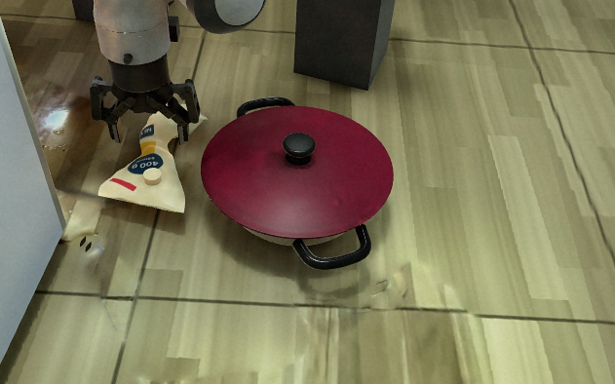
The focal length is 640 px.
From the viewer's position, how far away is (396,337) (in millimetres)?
778

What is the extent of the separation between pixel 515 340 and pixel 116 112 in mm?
604

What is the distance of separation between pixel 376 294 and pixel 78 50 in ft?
2.401

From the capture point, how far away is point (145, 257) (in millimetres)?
843

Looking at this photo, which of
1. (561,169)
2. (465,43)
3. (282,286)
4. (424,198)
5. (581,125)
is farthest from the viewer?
(465,43)

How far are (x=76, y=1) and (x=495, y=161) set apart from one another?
0.825 metres

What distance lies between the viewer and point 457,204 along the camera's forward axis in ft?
3.099

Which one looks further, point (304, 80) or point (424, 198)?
point (304, 80)

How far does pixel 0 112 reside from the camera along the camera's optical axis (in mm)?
636

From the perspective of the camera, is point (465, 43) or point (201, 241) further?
point (465, 43)

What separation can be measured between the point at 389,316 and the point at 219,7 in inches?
16.66

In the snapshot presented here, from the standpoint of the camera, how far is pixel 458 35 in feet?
4.199

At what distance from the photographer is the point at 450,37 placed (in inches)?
50.11

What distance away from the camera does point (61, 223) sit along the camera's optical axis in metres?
0.815

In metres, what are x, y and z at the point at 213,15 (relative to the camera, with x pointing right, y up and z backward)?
(-0.105, 0.199, -0.717)

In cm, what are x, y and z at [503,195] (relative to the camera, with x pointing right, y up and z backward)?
(29.6, -0.5, -96.3)

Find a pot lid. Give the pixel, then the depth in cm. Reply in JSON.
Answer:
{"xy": [316, 155], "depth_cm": 87.8}

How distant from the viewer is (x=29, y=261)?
734 mm
